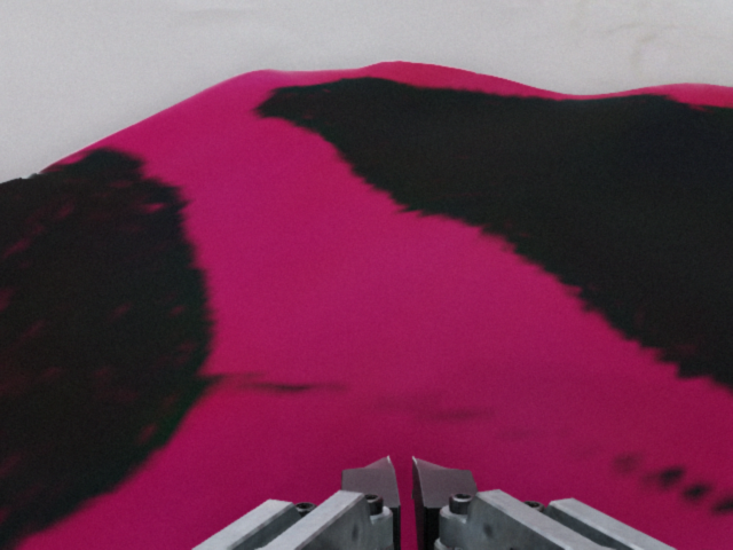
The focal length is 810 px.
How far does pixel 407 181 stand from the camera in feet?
1.021

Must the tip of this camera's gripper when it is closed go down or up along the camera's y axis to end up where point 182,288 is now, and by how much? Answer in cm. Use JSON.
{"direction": "up", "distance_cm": 4.9}

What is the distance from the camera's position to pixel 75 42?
367 mm

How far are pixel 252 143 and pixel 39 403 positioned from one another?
0.126 metres

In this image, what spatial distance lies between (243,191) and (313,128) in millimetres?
43

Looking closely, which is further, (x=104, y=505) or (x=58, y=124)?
(x=58, y=124)

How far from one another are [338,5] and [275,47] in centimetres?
4.7

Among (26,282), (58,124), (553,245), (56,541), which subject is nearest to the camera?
(56,541)

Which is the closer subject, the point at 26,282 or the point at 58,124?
the point at 26,282

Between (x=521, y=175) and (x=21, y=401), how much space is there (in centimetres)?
19.7

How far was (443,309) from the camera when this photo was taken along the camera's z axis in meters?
0.277

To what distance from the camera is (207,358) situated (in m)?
0.260

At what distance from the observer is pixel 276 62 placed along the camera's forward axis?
374mm

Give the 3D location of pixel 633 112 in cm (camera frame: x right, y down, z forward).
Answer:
(11.6, -7.0, 35.0)

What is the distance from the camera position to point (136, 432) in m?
0.241

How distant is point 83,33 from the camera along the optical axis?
1.217ft

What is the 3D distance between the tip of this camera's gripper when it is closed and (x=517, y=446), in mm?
44

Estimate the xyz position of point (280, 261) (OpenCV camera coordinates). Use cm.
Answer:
(-3.0, -0.5, 28.4)

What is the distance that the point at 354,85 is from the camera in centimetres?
34.5

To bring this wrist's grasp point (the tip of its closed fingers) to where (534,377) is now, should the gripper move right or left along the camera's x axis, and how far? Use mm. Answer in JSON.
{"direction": "right", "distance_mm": 46}

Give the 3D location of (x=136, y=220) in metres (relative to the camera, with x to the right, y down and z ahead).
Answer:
(-0.082, -0.019, 0.290)

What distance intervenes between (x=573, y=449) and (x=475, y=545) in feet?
0.369

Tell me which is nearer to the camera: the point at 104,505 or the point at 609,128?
the point at 104,505

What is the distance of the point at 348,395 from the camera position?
25.6 centimetres

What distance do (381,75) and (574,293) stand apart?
133 millimetres

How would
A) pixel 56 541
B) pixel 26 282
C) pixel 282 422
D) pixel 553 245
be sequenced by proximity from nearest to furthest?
pixel 56 541, pixel 282 422, pixel 26 282, pixel 553 245

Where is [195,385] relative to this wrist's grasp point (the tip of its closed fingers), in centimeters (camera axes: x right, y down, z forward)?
(-6.3, -1.9, 2.5)
